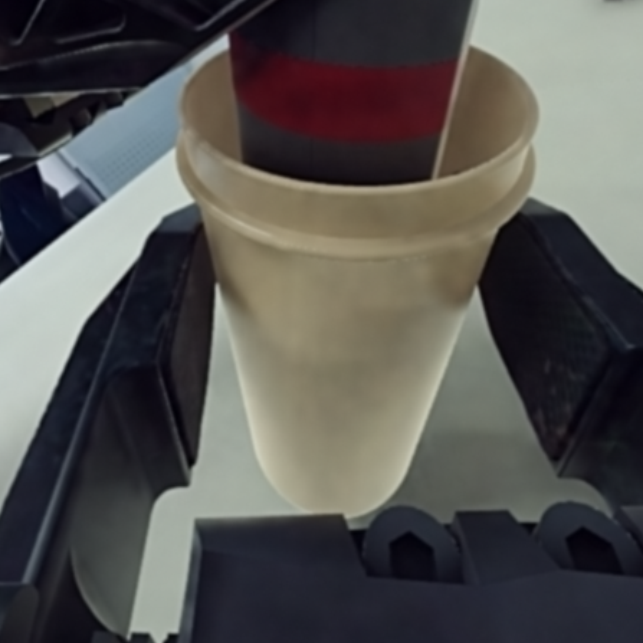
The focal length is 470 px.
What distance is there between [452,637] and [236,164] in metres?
0.045

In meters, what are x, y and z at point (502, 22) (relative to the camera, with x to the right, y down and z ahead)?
(0.162, -0.275, 0.369)

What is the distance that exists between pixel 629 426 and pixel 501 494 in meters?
0.095

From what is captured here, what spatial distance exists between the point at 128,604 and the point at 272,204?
0.168 feet

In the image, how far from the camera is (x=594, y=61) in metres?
0.266

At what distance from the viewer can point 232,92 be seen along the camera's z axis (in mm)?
81

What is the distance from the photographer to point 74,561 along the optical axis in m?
0.050

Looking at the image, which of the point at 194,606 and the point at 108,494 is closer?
the point at 194,606

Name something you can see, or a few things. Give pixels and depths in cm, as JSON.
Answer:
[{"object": "tan cup", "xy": [298, 259], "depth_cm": 6.3}]

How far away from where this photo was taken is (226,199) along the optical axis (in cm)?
6.0

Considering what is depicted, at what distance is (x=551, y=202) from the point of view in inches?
8.48

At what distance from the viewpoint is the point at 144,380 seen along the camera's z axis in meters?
0.059

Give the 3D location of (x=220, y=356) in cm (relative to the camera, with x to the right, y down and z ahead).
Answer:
(-5.7, 0.8, 26.4)

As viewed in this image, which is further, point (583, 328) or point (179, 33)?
point (583, 328)

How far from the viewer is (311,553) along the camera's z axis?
0.101 feet

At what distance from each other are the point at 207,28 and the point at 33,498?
0.170 feet

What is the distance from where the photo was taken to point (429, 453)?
0.177m
